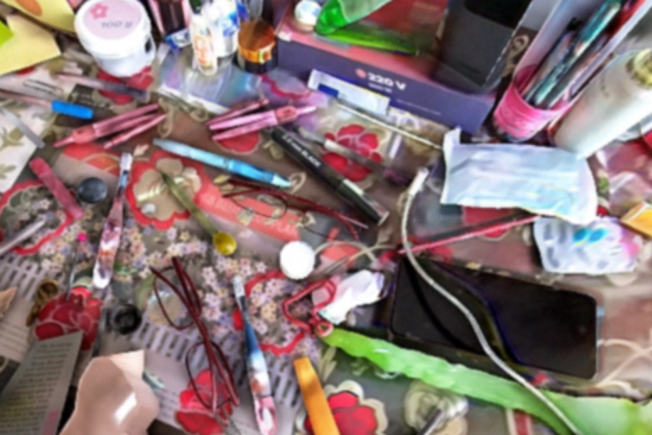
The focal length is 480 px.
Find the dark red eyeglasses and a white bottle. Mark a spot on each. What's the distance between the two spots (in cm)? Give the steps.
Dark red eyeglasses: at (167, 287), depth ≈ 41.5 cm
White bottle: at (616, 96), depth ≈ 38.3 cm
Difference across the image ≈ 39.9 cm
Depth difference = 41.5 - 38.3 = 3.2 cm
Total distance = √(difference across the image² + depth difference²) = √(39.9² + 3.2²) = 40.0 cm
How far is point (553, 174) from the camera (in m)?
0.446
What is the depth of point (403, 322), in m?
0.403
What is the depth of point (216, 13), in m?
0.453
